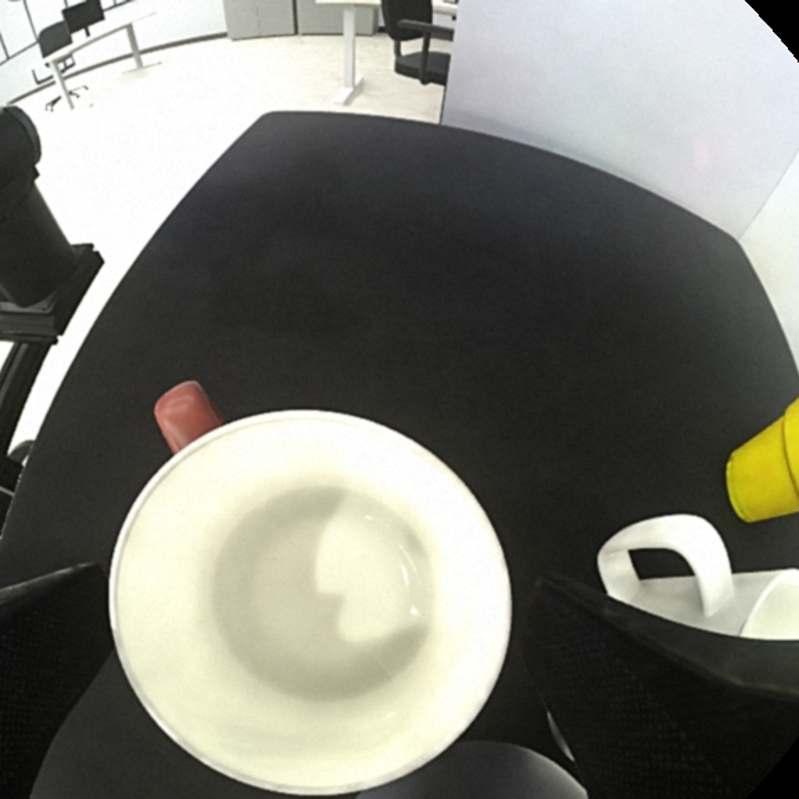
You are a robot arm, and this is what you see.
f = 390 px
How far is the yellow cup at (x=760, y=484) beyond where the jaws currently end, along the gripper axis? Reply in plain English.
Roughly 5.0 cm ahead of the tips.
How far above or below the gripper's pointing line does the spot at (x=300, y=382) sit in the in-hand camera? Reply in plain English.
4.8 cm up in the tool frame.
What is the depth gap between the gripper fingertips and the spot at (x=300, y=382), along the approach direction only? Reply in plain English.
The spot at (x=300, y=382): 11.3 cm.
